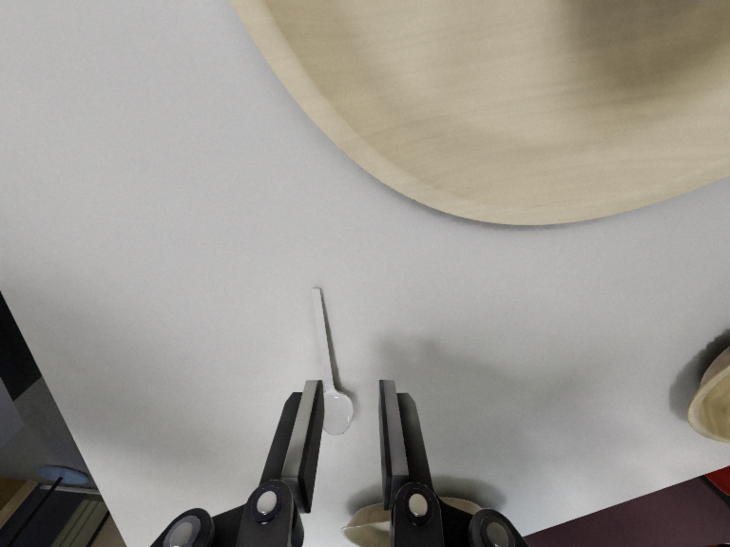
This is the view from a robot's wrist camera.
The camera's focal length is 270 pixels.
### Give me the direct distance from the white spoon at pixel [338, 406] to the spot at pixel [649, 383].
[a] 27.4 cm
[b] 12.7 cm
a

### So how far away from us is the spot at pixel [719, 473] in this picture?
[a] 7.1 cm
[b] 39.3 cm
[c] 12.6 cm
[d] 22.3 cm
b

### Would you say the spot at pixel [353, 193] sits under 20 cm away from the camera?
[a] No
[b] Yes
b

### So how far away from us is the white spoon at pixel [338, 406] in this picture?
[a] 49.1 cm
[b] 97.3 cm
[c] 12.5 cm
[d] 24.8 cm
d

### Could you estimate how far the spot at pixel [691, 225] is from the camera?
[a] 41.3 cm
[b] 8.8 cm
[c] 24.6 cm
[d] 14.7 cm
d

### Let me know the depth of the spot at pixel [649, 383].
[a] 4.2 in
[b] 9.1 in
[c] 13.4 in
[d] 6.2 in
b

